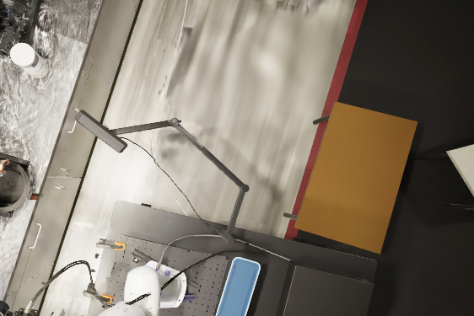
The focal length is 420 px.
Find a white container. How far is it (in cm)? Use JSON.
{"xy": [22, 50], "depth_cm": 138.7}
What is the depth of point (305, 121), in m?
2.605
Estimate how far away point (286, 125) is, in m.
2.583
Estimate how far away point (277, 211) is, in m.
2.580
